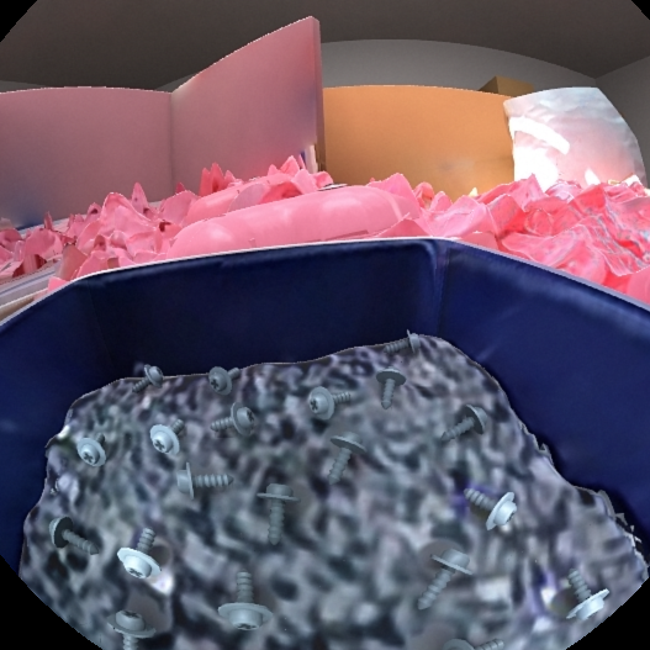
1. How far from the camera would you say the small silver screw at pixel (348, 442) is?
4.9 centimeters
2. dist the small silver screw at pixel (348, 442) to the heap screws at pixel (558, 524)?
4.5 centimeters
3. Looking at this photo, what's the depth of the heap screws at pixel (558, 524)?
3.2 centimeters
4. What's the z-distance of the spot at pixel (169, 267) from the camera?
9.0 centimeters
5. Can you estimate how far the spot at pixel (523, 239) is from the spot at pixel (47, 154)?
104.3 centimeters
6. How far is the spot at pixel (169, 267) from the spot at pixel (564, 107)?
75.2 centimeters
